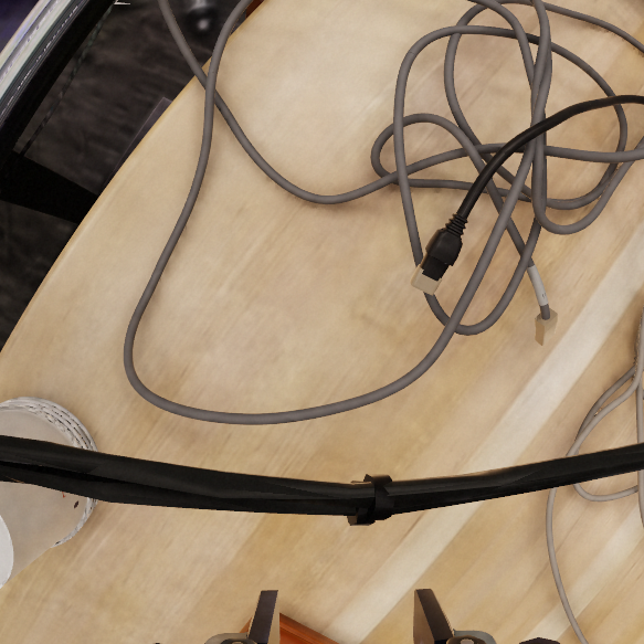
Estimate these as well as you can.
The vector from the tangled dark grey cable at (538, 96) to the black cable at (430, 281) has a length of 10.4 cm.
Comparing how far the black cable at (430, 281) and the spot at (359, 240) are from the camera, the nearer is the black cable at (430, 281).
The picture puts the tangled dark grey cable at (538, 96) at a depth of 24.2 cm.
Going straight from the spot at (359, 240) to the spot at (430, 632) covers 21.3 cm.
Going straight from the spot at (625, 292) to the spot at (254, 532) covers 27.5 cm.
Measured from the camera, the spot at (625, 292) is 32.9 cm away.
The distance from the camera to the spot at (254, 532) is 31.6 cm.
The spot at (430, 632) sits 14.4 cm from the camera.
